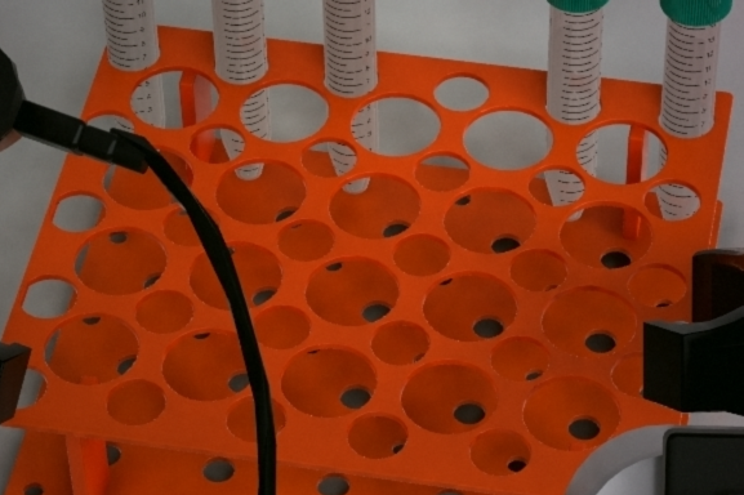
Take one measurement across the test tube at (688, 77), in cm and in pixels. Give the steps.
True span: about 1.7 cm
Endpoints: (662, 76), (716, 80)
Apparent span = sqrt((716 - 662)^2 + (80 - 76)^2) = 54 px
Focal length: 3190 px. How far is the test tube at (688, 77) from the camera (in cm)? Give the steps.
Distance from the camera = focal length * true span / apparent span = 3190 * 1.7 / 54 = 100.4 cm
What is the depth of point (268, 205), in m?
1.063
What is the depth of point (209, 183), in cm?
100.1
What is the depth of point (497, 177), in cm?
100.0
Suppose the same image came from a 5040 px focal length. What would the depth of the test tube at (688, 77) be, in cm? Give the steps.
Distance from the camera = focal length * true span / apparent span = 5040 * 1.7 / 54 = 158.7 cm
